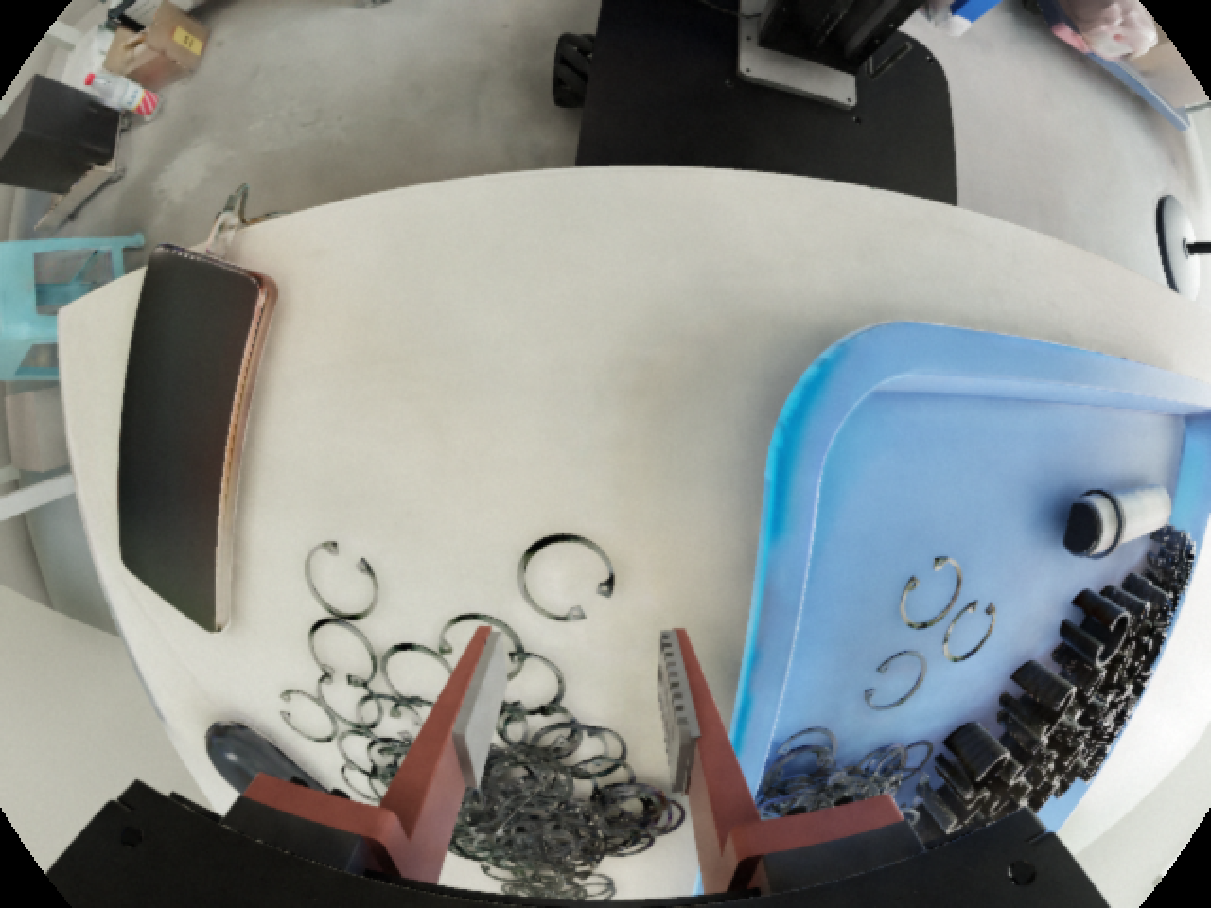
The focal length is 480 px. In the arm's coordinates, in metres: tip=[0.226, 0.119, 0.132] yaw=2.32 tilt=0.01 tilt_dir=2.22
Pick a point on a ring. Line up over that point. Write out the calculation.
Ring: pixel (534, 547)
Going straight down, the gripper lands at: (586, 581)
Gap right in the image ≈ -0.018 m
Gap up in the image ≈ 0.014 m
Image right, in the arm's axes = (cos(yaw), sin(yaw)) = (cos(2.32), sin(2.32)) = (-0.681, 0.732)
Image up, in the arm's axes = (-sin(yaw), cos(yaw)) = (-0.732, -0.681)
Move = gap right × image right + gap up × image up = -0.018 × (-0.681, 0.732) + 0.014 × (-0.732, -0.681) = (0.002, -0.023) m
Goal = tip + move = (0.226, 0.119) + (0.002, -0.023) = (0.228, 0.096) m
Distance to move = √(0.002² + (-0.023)²) = 0.023 m
Lined up before moving (within 0.02 m)? 0.023 ≥ 0.02, so no
